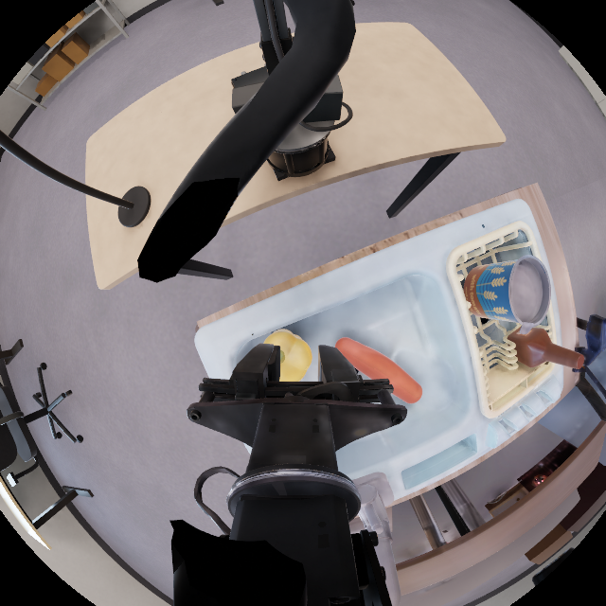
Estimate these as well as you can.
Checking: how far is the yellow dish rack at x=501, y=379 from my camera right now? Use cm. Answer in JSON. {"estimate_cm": 21.4}
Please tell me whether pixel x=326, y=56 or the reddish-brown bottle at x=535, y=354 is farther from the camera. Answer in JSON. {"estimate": "reddish-brown bottle at x=535, y=354"}
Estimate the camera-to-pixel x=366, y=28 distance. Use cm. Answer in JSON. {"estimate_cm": 29.3}
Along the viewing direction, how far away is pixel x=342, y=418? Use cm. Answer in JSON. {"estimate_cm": 10.0}
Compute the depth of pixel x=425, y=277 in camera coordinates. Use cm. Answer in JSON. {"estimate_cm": 21.6}
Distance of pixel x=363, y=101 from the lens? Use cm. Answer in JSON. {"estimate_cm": 30.6}
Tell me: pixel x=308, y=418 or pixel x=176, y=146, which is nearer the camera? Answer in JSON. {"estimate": "pixel x=308, y=418"}
